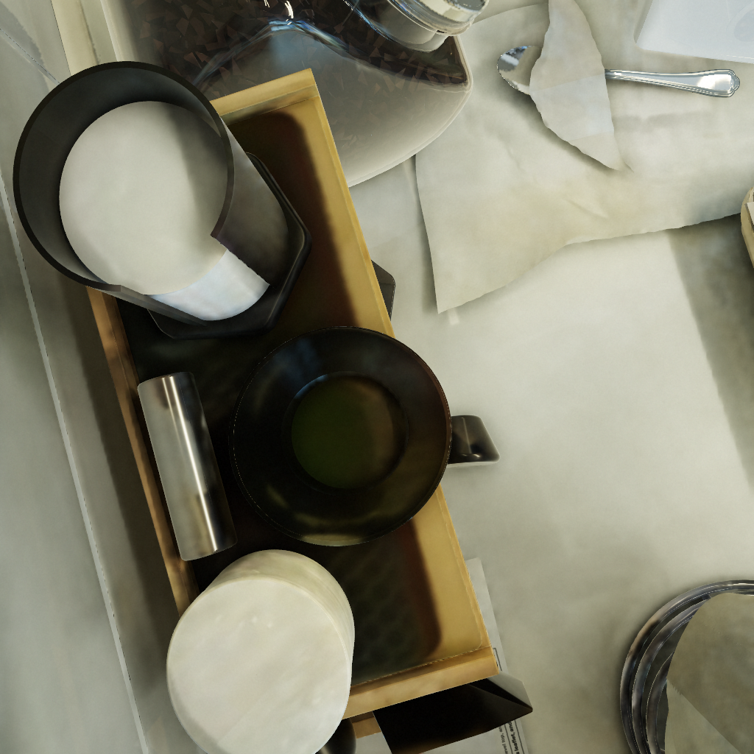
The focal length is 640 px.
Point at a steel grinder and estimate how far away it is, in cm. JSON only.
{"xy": [182, 471], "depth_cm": 24.2}
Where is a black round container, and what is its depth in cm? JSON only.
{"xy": [261, 407], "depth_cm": 24.5}
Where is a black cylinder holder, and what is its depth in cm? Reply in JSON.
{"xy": [45, 148], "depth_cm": 19.7}
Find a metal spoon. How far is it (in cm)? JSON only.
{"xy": [721, 86], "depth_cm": 44.8}
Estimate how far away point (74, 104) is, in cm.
19.6
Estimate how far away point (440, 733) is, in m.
0.264
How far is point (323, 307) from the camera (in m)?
0.264
